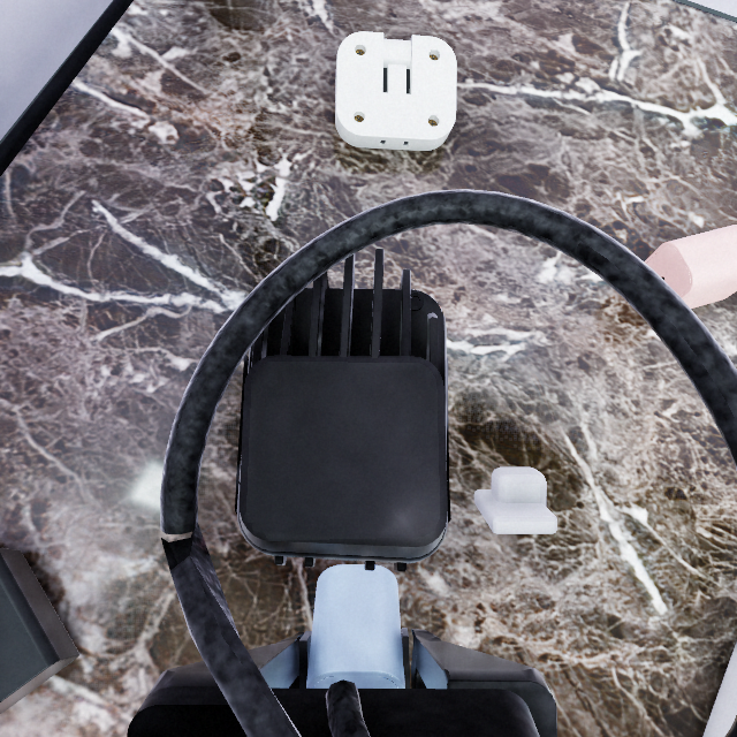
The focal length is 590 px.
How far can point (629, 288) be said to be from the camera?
0.080m

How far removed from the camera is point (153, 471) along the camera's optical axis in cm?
25.8

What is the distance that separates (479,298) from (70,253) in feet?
0.669

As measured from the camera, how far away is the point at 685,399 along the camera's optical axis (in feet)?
0.965

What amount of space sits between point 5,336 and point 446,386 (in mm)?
248

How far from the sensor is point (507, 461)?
274 millimetres

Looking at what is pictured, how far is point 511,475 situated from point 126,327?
24.1cm

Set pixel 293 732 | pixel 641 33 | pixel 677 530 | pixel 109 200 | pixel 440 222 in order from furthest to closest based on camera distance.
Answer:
pixel 641 33 → pixel 109 200 → pixel 677 530 → pixel 440 222 → pixel 293 732

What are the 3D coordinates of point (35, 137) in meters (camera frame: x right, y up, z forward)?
(-0.175, 0.121, 0.313)

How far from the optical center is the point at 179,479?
0.273 ft

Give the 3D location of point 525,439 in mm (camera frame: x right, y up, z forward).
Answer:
(74, -33, 279)

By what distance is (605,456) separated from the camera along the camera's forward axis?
28.0cm

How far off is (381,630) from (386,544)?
98 mm

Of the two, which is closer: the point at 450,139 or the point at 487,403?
the point at 487,403

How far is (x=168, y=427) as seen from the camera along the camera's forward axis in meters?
0.265

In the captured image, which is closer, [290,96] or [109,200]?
[109,200]

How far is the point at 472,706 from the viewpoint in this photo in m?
0.103
